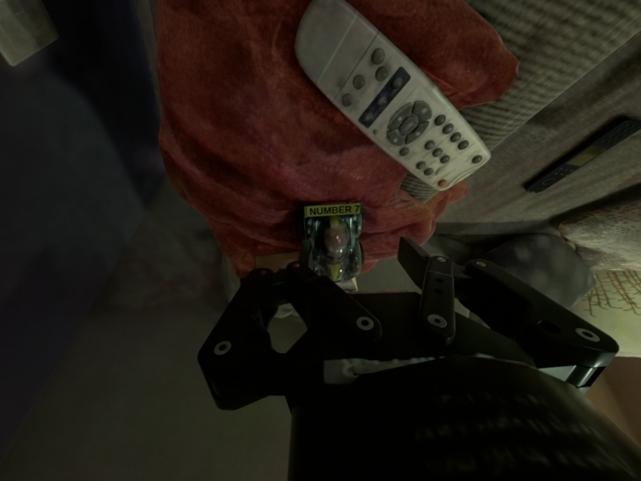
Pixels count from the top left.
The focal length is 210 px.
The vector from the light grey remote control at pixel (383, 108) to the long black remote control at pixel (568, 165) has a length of 65 cm.
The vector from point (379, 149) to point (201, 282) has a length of 94 cm.
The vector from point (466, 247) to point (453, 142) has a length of 86 cm.
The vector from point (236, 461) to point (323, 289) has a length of 99 cm.
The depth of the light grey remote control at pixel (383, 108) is 14 cm.
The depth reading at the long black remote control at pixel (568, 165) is 49 cm.
